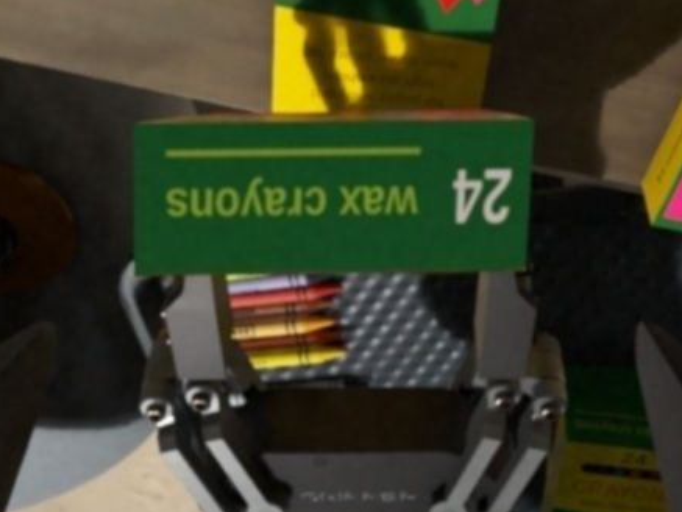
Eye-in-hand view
[INFO] the spot at pixel (150, 267) distance from lens: 21 centimetres
[INFO] nearer the camera, the spot at pixel (433, 22) or the crayon box at (403, 200): the crayon box at (403, 200)
[INFO] distance camera to the spot at pixel (292, 478): 34 centimetres
[INFO] the spot at pixel (394, 135) z distance from camera: 20 centimetres
[INFO] est. distance the spot at pixel (394, 135) to the crayon box at (403, 200): 1 centimetre
[INFO] the spot at pixel (433, 22) to the spot at pixel (150, 267) dist: 19 centimetres
[INFO] camera proximity the spot at pixel (503, 406) vs the spot at pixel (97, 383): the spot at pixel (503, 406)
